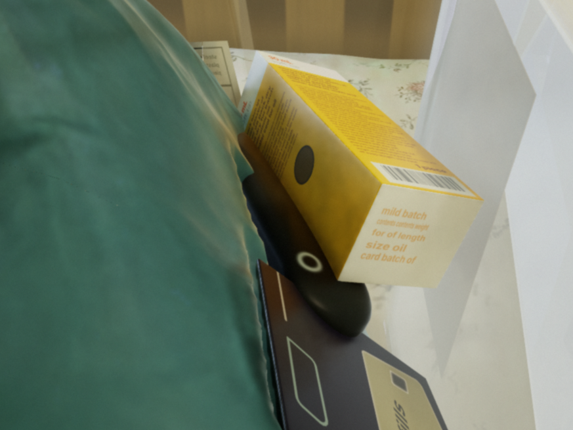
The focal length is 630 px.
Q1. Less than 0.32 m from the camera: is that where the surface at (389, 422) is? Return a boolean.
A1. true

Q2. How much distance separates the camera from the surface at (403, 258)? Roughly is fine.
A2. The camera is separated from the surface at (403, 258) by 0.23 m.

Q3. Ranking the surface at (106, 44) and the surface at (329, 155) by distance from the camera, which comes out farther?
A3. In this photo, of the surface at (106, 44) and the surface at (329, 155), the more distant one is the surface at (329, 155).

Q4. I wonder if the surface at (202, 207) is further away from the camera than the surface at (240, 333). Return a boolean.
A4. true

